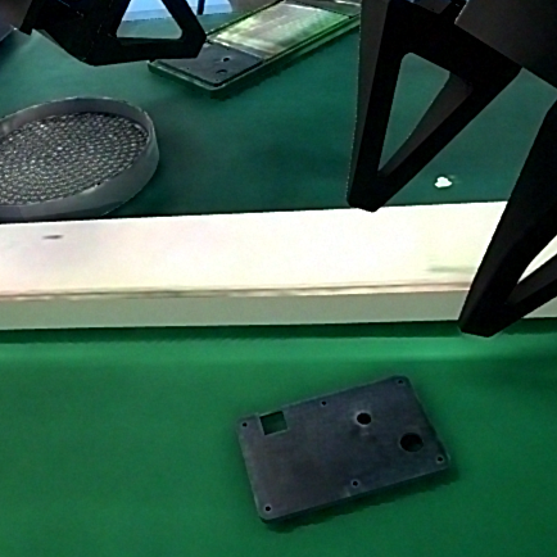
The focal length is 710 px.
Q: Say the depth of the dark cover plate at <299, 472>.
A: 255 millimeters
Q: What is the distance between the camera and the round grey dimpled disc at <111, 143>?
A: 427 millimeters
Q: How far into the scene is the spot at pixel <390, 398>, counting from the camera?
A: 275 millimeters
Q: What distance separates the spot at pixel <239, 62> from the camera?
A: 495 millimeters
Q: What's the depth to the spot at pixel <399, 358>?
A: 295 millimeters
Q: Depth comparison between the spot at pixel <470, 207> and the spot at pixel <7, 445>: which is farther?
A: the spot at pixel <470, 207>
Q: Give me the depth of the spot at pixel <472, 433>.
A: 265 millimeters
